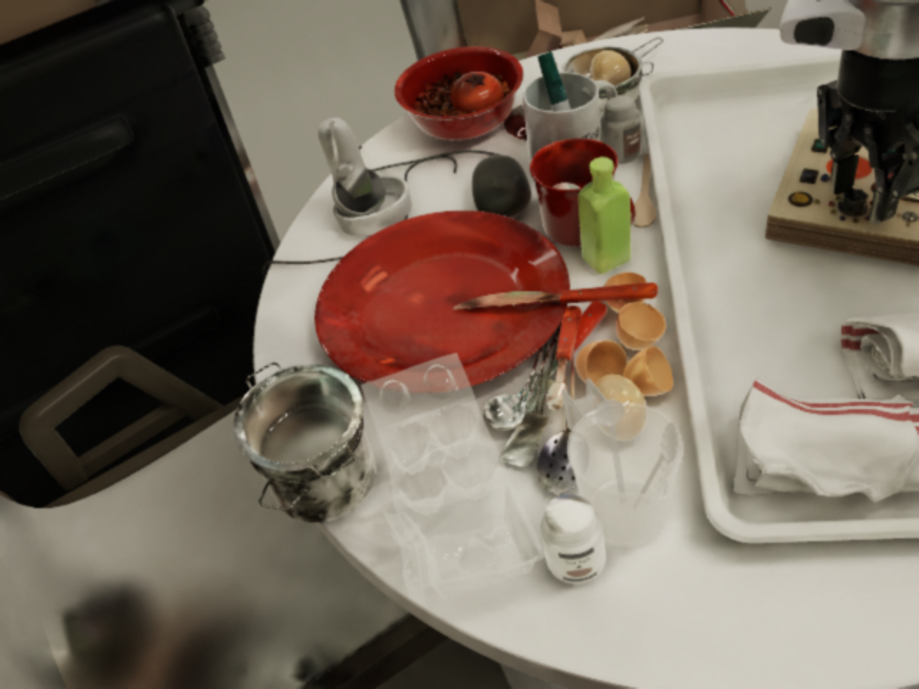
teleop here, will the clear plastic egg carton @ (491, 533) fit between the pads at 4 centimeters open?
no
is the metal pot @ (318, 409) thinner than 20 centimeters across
yes
